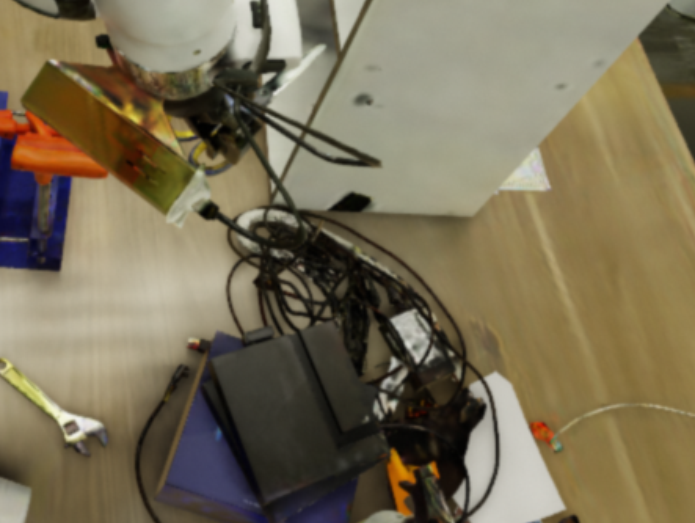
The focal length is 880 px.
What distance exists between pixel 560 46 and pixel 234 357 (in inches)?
18.36

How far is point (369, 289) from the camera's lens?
113.0cm

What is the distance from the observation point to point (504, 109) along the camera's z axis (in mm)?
998

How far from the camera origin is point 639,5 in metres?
0.858

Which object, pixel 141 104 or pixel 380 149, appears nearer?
pixel 141 104

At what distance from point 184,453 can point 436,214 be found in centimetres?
50.7

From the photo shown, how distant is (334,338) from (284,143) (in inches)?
13.11

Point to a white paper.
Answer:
(518, 481)

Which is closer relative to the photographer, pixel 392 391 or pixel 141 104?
pixel 141 104

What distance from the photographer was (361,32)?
841 millimetres

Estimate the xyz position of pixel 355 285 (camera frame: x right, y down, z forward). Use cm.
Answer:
(0.9, 2.9, 112.3)

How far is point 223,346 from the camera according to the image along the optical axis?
3.147 feet

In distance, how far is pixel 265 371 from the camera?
3.022 ft

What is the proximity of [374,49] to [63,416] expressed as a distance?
51.1cm

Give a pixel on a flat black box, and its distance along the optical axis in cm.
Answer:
(320, 405), 93.2 cm

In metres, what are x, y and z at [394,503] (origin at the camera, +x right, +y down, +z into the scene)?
(0.051, 0.268, 1.003)

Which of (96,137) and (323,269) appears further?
(323,269)

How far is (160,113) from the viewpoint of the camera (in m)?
0.594

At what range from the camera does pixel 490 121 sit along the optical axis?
1019 mm
